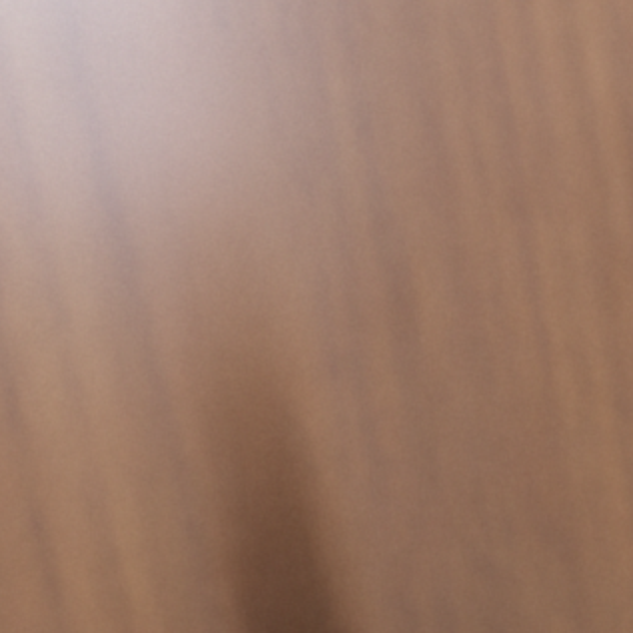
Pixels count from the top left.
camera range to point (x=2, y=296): 6.6 inches
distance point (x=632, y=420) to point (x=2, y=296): 3.2 inches
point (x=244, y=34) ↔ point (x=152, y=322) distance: 1.5 inches
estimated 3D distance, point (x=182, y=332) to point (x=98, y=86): 1.3 inches
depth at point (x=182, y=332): 6.6 inches
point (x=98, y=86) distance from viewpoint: 6.4 inches
